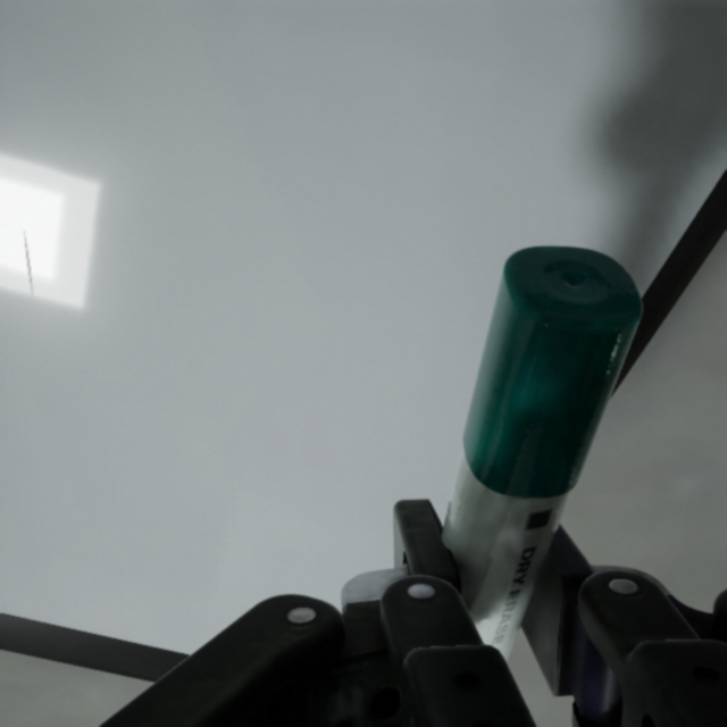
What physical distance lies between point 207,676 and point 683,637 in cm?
6.3

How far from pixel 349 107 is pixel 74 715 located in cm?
32.3

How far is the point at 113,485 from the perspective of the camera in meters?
0.291

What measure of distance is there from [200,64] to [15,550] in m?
0.197

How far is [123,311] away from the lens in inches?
9.89

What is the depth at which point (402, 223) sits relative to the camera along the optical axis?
0.770ft

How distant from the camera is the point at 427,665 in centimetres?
9.8

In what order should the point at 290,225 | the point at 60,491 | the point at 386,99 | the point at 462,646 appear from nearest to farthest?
the point at 462,646, the point at 386,99, the point at 290,225, the point at 60,491

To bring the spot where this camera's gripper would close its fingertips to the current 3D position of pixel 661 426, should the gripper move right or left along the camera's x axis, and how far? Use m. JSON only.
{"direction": "right", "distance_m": 0.084}

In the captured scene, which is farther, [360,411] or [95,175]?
[360,411]

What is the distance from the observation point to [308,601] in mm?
122

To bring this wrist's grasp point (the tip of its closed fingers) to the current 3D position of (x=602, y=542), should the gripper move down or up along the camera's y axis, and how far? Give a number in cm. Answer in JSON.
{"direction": "down", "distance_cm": 3.4}

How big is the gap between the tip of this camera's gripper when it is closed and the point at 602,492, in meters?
0.156

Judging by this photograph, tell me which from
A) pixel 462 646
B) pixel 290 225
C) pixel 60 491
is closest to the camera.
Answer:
pixel 462 646

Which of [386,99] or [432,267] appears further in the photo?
[432,267]

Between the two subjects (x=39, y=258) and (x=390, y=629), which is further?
(x=39, y=258)

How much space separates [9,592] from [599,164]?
0.265 meters

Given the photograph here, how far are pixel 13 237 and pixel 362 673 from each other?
0.174m

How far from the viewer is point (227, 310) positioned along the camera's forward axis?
9.88 inches

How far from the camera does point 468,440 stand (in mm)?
129

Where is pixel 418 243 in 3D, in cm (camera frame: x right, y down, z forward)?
(1.6, -3.4, 23.8)

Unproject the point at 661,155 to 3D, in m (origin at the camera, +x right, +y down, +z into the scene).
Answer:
(0.080, -0.056, 0.223)

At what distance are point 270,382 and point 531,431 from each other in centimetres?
15.9

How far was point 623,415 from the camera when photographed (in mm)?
291

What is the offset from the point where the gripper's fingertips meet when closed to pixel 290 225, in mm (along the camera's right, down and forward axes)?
(-42, -75, 63)

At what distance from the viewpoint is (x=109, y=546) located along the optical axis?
0.309 metres

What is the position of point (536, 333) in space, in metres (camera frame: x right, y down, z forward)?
(0.022, -0.004, 0.106)
